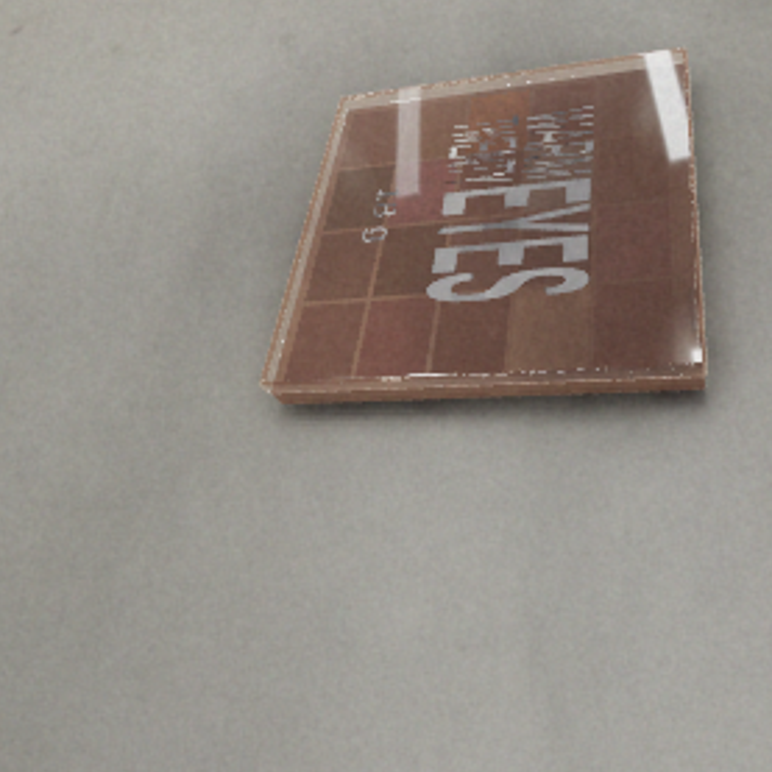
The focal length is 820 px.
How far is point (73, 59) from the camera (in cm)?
33.9
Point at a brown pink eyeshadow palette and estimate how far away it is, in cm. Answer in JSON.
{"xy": [542, 165], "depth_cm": 21.7}
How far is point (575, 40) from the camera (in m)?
0.262
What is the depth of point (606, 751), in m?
0.147
